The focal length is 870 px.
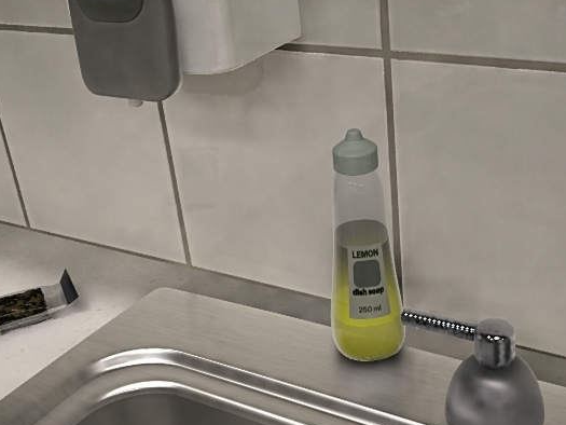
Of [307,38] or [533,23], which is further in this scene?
[307,38]

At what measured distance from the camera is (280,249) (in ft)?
2.242

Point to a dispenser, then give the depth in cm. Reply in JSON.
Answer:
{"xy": [140, 4], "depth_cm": 51.1}

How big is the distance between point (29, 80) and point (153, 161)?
0.460 feet

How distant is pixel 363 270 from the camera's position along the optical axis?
56.6 cm

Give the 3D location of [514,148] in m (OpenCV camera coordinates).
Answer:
(0.143, -0.040, 0.536)

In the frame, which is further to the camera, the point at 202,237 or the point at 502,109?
the point at 202,237

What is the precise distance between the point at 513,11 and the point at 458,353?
236 mm

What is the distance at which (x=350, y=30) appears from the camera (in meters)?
0.566

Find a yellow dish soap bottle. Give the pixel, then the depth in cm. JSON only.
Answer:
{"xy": [358, 324], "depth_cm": 57.9}

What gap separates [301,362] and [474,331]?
0.475ft

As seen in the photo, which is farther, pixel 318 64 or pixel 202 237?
pixel 202 237

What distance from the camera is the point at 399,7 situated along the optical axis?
540mm

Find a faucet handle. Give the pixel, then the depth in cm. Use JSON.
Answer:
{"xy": [499, 354], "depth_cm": 49.6}

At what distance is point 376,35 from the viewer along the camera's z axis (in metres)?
0.557

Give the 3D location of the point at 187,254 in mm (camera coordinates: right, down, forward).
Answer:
(-82, 36, 749)

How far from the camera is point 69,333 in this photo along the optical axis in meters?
0.681

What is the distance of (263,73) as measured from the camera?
2.034ft

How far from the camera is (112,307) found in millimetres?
709

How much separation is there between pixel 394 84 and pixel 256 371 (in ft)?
0.709
